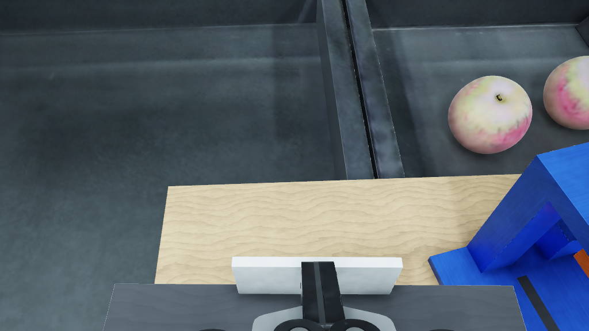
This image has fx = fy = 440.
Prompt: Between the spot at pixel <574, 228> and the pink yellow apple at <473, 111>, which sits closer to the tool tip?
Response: the spot at pixel <574, 228>

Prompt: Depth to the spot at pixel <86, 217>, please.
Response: 0.453 m

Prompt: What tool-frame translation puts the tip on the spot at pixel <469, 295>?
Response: right: 0.062 m, then down: 0.017 m, then forward: 0.026 m

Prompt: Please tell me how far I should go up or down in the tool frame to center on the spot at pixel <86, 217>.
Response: down: 0.083 m

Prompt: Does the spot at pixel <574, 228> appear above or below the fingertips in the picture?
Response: above

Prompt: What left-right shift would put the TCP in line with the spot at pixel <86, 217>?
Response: left: 0.222 m

